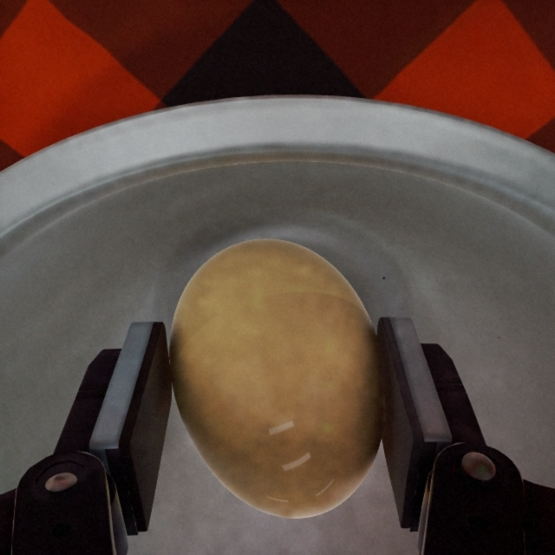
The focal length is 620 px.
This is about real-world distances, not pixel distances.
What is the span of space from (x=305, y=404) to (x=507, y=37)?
114 millimetres

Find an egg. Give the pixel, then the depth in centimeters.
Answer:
(299, 417), 10.5 centimeters

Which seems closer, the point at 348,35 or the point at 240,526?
the point at 348,35

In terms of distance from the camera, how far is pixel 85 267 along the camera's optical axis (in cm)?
17.4

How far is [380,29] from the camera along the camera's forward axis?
159mm

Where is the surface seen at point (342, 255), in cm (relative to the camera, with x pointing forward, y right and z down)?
(19.3, 2.0, -0.7)

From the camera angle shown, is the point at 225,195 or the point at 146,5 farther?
the point at 225,195

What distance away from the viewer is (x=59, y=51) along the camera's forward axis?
162 millimetres

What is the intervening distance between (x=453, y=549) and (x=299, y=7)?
0.131 metres

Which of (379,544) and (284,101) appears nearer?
(284,101)

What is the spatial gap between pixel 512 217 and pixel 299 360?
58 mm

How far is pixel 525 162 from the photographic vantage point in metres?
0.100

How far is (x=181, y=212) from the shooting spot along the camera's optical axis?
0.584ft

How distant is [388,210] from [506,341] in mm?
55

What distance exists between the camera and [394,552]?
0.213 m

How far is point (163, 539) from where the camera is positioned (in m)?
0.213

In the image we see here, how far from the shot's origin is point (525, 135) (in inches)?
6.87

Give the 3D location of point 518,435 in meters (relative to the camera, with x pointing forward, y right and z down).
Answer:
(0.192, 0.075, 0.049)
